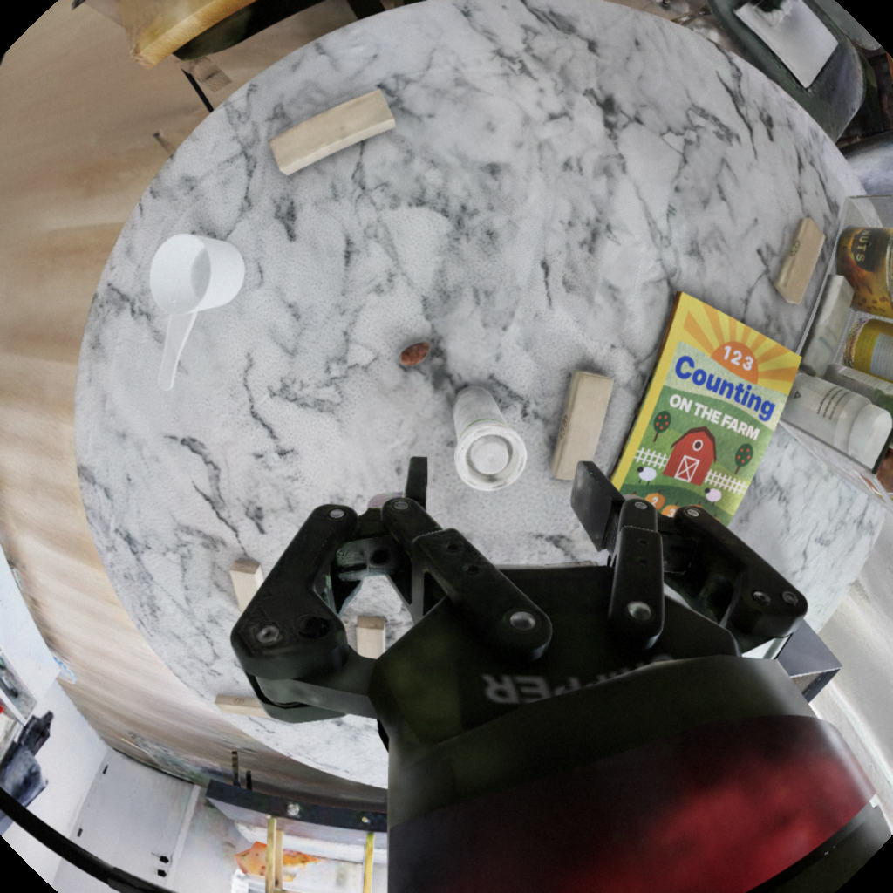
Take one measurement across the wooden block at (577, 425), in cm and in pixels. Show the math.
Actual size: about 2.8 cm
Edge pixels: (561, 422), (600, 431)
Size in the image = sqrt((600 - 561)^2 + (431 - 422)^2) = 40 px
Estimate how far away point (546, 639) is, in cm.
6.8
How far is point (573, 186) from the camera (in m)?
0.215
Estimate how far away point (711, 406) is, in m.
0.264
